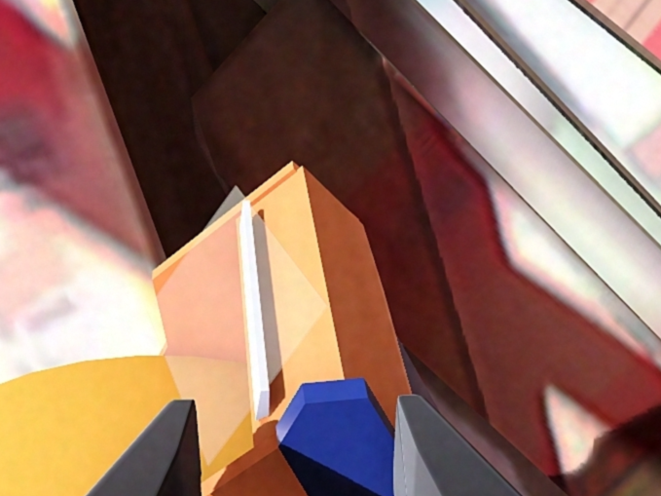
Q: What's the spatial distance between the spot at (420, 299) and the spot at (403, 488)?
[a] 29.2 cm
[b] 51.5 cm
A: [a]
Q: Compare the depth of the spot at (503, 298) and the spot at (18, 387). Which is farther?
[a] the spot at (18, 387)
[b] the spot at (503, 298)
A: [b]
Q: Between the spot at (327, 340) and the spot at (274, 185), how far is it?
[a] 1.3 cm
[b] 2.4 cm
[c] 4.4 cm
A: [c]
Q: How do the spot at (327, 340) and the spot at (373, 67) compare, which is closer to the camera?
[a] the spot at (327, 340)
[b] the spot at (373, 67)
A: [a]
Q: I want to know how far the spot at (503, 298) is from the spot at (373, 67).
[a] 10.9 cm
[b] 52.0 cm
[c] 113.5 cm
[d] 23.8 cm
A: [a]
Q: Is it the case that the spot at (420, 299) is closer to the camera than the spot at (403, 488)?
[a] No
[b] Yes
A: [a]
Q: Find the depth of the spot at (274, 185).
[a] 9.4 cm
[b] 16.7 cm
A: [b]
